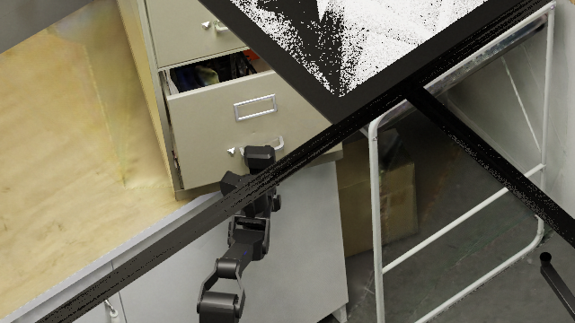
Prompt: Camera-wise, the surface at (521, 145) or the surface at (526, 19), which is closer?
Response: The surface at (526, 19)

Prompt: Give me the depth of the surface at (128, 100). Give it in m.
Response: 4.63 m

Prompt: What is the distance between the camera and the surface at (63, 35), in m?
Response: 4.77 m

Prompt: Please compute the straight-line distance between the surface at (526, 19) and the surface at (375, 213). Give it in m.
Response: 0.58 m

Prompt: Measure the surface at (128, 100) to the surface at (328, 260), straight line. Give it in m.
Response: 0.71 m

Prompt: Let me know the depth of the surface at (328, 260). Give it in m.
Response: 5.01 m

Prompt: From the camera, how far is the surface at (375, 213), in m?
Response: 4.75 m

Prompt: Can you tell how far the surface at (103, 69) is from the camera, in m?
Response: 4.70 m

